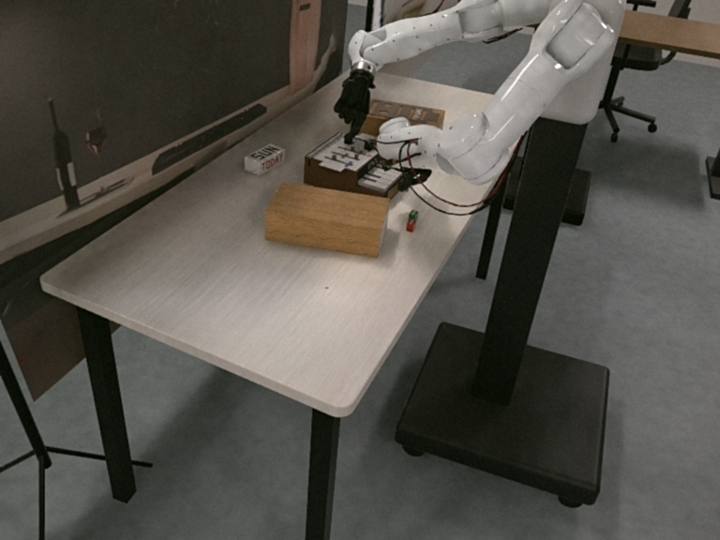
I need to know which of the calendar at (258, 167) and the wooden box at (315, 218) is farther from the camera. Answer in a sentence.
That would be the calendar.
Compared to the surface at (550, 231), how much farther from the lens is the surface at (486, 371)? Tell me briefly.
0.30 meters.
What distance is there between the calendar at (258, 167) and the surface at (715, 320)? Tell me briefly.
roughly 1.97 meters
Which sits in front relative to the camera, the brown panel at (420, 110) or the surface at (57, 232)? Answer in a sentence.
I'd say the surface at (57, 232).
How far back from the lens is the surface at (633, 416)? Answer in a sentence.
The depth is 2.29 meters.
Is the surface at (105, 421) in excess of 4 meters from the lens? (Y/N)
N
Let me check the distance from the wooden box at (315, 218) to the brown panel at (420, 110). Tell me briefly.
0.75 meters or so.
If you measured from the camera, would the surface at (264, 29) or the surface at (715, 320) be closer? Answer in a sentence.
The surface at (264, 29) is closer to the camera.
